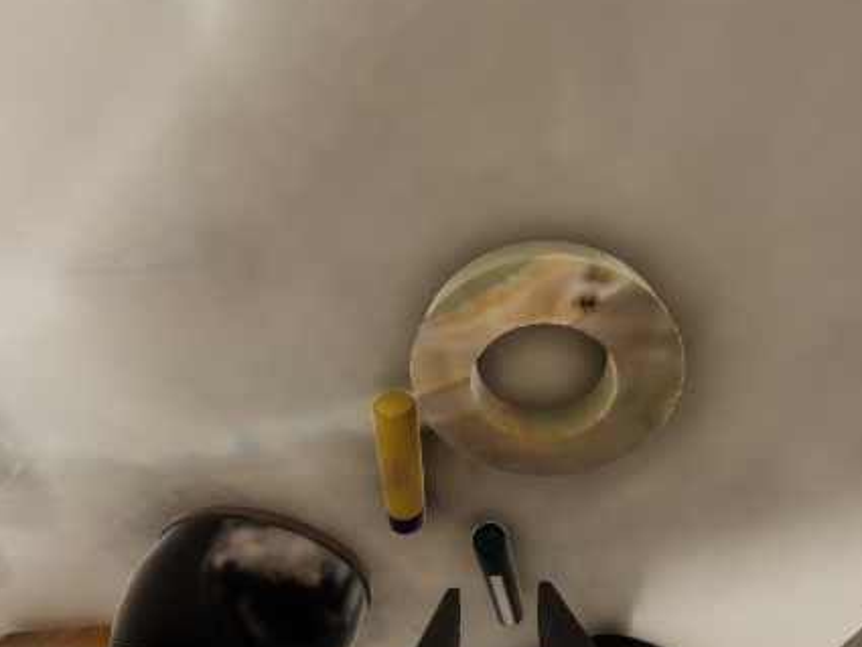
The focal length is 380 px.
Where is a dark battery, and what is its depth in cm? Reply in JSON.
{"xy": [485, 536], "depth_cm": 10.3}
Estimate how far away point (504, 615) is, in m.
0.117
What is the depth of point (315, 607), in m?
0.106
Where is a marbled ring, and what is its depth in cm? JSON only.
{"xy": [483, 426], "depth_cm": 7.8}
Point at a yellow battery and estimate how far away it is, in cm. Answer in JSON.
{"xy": [386, 408], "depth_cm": 8.0}
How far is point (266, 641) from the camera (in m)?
0.097
